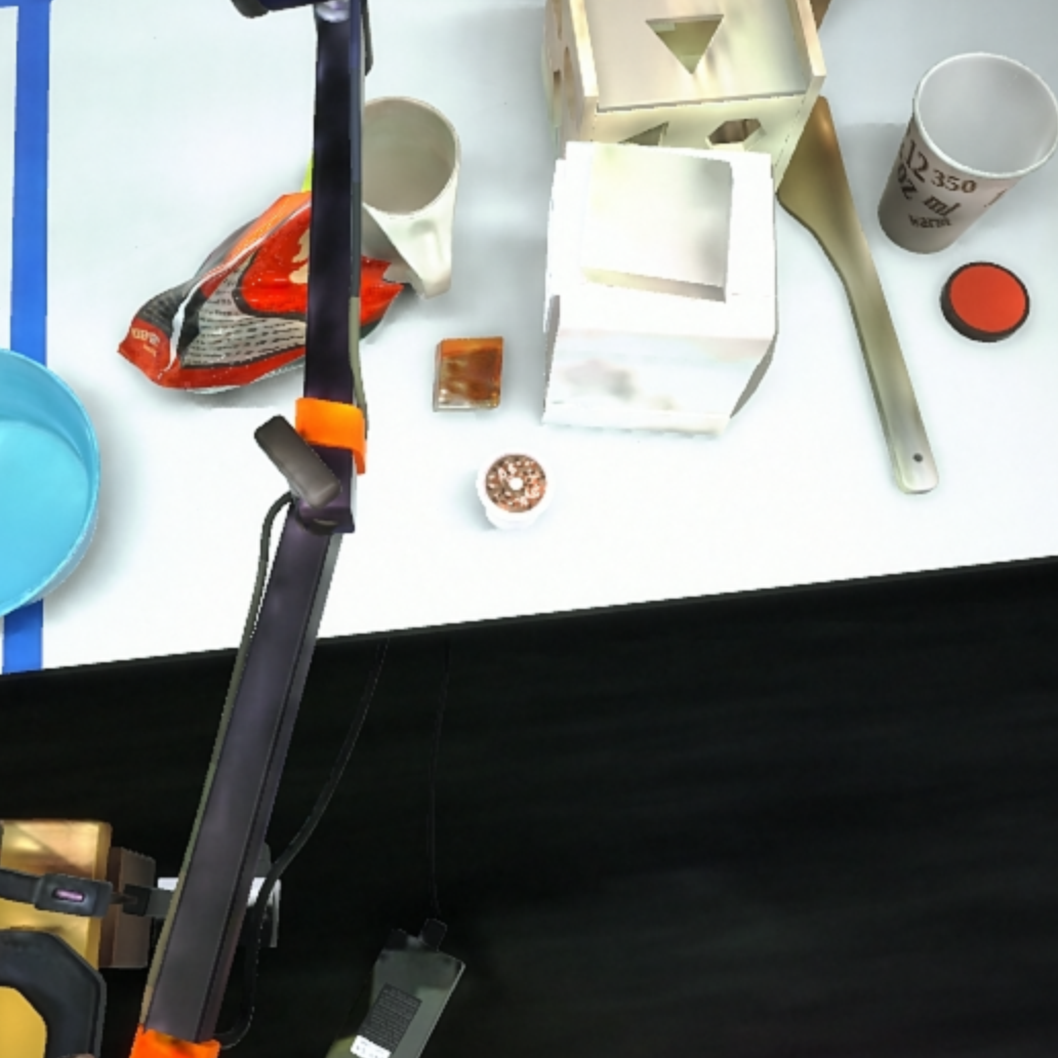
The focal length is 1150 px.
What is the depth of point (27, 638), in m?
0.691
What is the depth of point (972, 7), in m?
0.850
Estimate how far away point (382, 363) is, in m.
0.752
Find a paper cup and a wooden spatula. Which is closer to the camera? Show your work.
Paper cup: at (929, 185), depth ≈ 71.0 cm
Wooden spatula: at (806, 173), depth ≈ 79.6 cm
Depths: 71.0 < 79.6
Closer: paper cup
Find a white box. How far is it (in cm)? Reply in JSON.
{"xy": [702, 361], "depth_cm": 64.5}
